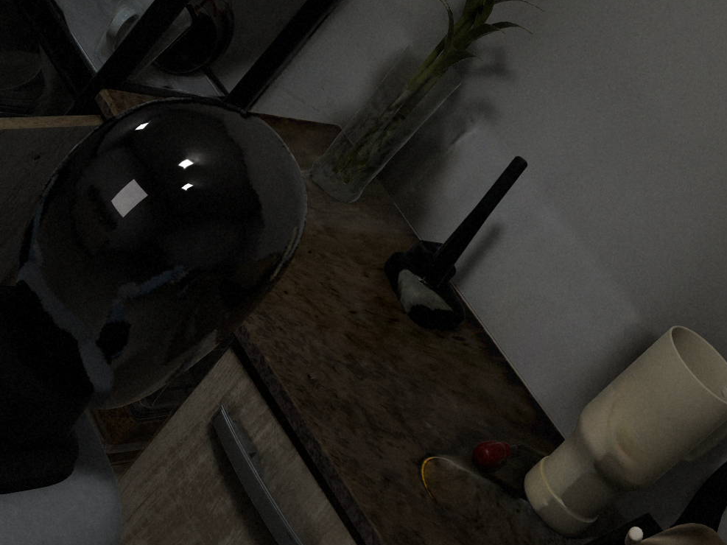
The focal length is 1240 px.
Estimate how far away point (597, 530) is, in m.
1.407
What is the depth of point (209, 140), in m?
0.732
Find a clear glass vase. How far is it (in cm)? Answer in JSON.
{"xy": [405, 102], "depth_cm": 151.2}
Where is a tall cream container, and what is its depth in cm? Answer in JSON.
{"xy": [683, 405], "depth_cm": 125.7}
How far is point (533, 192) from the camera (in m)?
1.576
